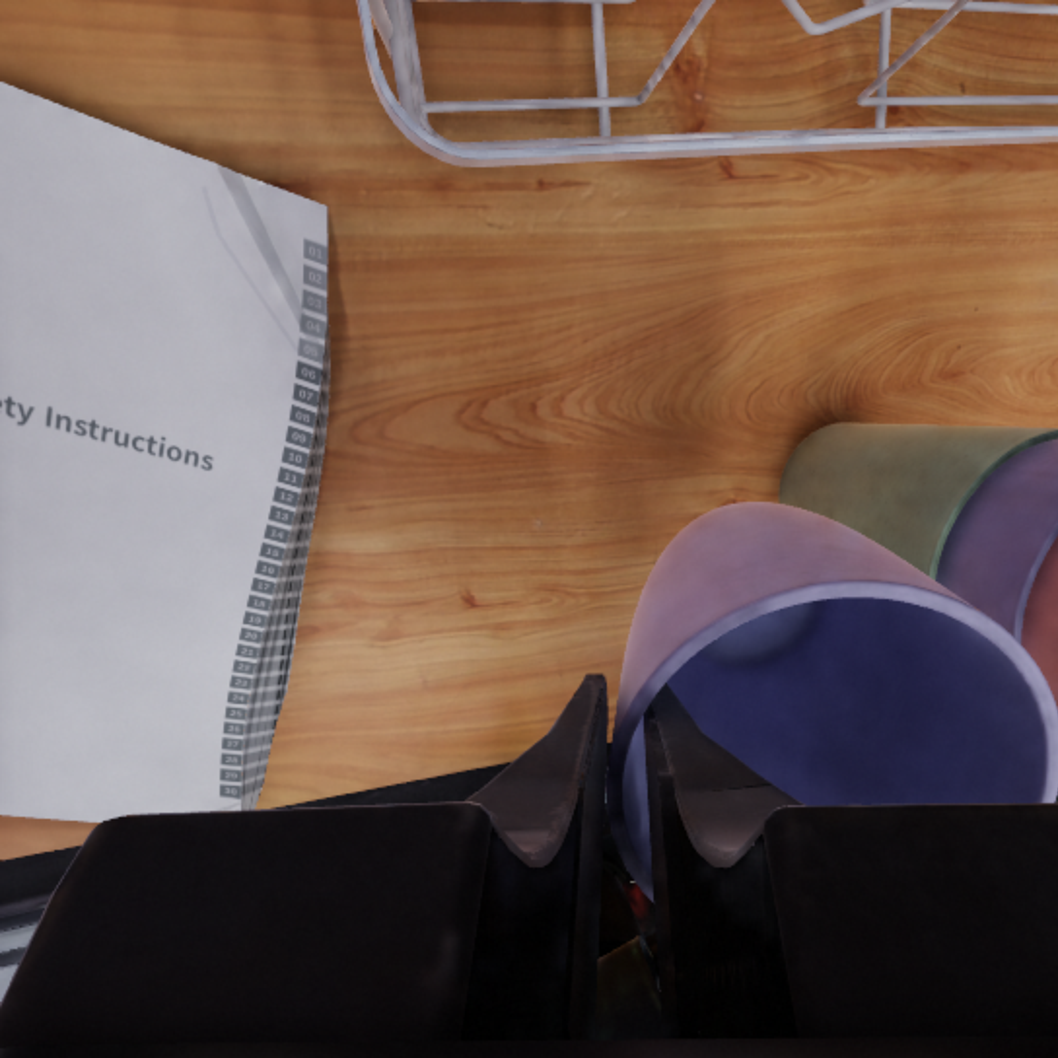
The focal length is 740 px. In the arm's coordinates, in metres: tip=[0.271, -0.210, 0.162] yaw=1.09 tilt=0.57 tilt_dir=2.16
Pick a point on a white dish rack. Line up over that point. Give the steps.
White dish rack: at (397, 24)
Going straight down, the gripper lands at: (492, 483)
Error right in the image ≈ -0.022 m
Error up in the image ≈ 0.134 m
Image right, in the arm's axes = (cos(yaw), sin(yaw)) = (cos(1.09), sin(1.09)) = (0.462, 0.887)
Image up, in the arm's axes = (-sin(yaw), cos(yaw)) = (-0.887, 0.462)
Move = error right * image right + error up * image up = -0.022 * (0.462, 0.887) + 0.134 * (-0.887, 0.462) = (-0.129, 0.042) m
New position = tip + move = (0.271, -0.210) + (-0.129, 0.042) = (0.142, -0.168) m
Length of the move = sqrt((-0.129)^2 + 0.042^2) = 0.136 m
Lined up before the move (within 0.02 m)? 0.136 >= 0.02, so no
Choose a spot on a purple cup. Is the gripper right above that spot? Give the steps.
Purple cup: at (1012, 498)
Going straight down, the gripper lands at: (492, 483)
Error right in the image ≈ 0.134 m
Error up in the image ≈ 0.012 m, ignoring height (the point only appears below the landing spot because of the viewpoint)
Image right, in the arm's axes = (cos(yaw), sin(yaw)) = (cos(1.09), sin(1.09)) = (0.462, 0.887)
Image up, in the arm's axes = (-sin(yaw), cos(yaw)) = (-0.887, 0.462)
Move = error right * image right + error up * image up = 0.134 * (0.462, 0.887) + 0.012 * (-0.887, 0.462) = (0.051, 0.124) m
New position = tip + move = (0.271, -0.210) + (0.051, 0.124) = (0.322, -0.086) m
Length of the move = sqrt(0.051^2 + 0.124^2) = 0.134 m
Lined up (within 0.02 m)? 0.134 >= 0.02, so no
